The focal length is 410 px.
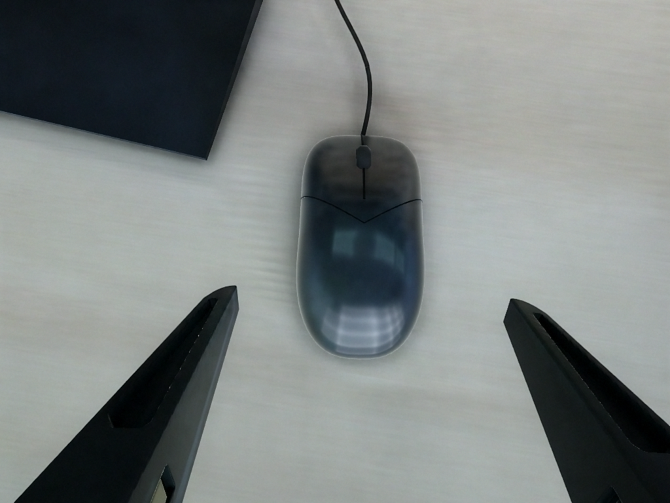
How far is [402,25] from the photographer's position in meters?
0.210

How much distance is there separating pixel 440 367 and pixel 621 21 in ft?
0.656

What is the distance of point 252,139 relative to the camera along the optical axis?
197 millimetres

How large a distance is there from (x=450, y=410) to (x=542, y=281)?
7.0 centimetres

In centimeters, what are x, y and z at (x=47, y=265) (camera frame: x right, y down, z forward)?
(-12.9, 0.6, 18.4)

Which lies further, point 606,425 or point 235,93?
point 235,93

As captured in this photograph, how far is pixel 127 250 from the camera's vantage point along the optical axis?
185 millimetres

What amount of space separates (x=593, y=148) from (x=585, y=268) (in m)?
0.059

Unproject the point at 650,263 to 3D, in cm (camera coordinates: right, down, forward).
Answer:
(14.2, 0.5, 18.4)

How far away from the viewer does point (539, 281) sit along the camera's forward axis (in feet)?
0.599

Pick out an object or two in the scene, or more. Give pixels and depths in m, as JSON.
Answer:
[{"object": "mouse cable", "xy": [365, 123], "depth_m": 0.193}, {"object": "black computer mouse", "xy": [357, 246], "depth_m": 0.151}]

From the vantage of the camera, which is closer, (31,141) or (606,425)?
(606,425)

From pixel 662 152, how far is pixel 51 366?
0.965 feet

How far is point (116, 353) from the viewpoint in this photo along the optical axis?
17.6 cm

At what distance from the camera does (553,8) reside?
0.697 feet

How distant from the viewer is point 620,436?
77mm

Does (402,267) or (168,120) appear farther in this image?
(168,120)

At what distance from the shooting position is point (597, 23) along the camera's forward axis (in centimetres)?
21.1
